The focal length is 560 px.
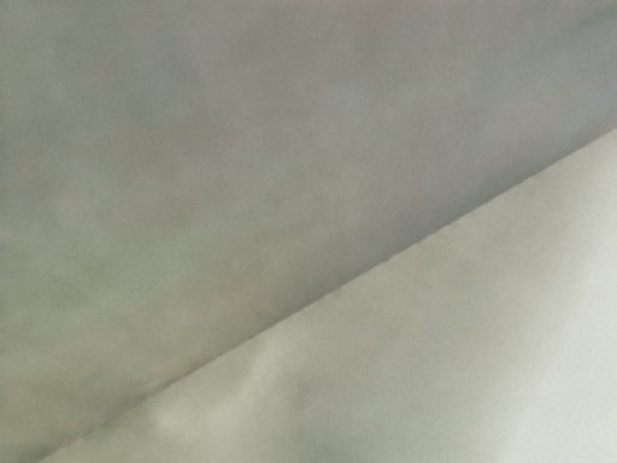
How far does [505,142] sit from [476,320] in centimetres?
4.8

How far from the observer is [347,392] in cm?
14.9

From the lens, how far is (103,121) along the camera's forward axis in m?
0.07

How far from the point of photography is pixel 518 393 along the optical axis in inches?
5.65

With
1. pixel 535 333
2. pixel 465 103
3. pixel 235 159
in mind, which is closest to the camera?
pixel 235 159

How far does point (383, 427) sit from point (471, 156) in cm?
7.2

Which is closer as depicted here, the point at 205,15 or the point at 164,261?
the point at 205,15

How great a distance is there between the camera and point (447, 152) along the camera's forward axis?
0.418ft

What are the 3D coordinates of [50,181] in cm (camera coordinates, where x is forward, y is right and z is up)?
(7.4, -3.4, 0.7)

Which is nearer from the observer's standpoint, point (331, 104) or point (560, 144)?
point (331, 104)

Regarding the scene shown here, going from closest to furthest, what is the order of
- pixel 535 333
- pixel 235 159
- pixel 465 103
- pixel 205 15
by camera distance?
pixel 205 15 < pixel 235 159 < pixel 465 103 < pixel 535 333

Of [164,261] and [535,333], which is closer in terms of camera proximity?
[164,261]

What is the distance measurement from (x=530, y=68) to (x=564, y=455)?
92mm

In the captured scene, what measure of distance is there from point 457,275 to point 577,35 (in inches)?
2.75

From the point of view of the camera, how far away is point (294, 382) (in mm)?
152

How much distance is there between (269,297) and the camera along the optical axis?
0.14 m

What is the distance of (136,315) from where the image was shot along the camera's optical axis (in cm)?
11.5

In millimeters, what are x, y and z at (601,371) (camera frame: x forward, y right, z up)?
(143, 75, -36)

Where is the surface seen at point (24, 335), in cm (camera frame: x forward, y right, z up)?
(10.0, -5.0, -1.9)

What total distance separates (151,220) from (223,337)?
0.06 metres

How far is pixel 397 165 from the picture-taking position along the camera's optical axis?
12.0 cm

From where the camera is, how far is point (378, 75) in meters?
0.09

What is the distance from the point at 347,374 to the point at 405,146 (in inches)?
2.63
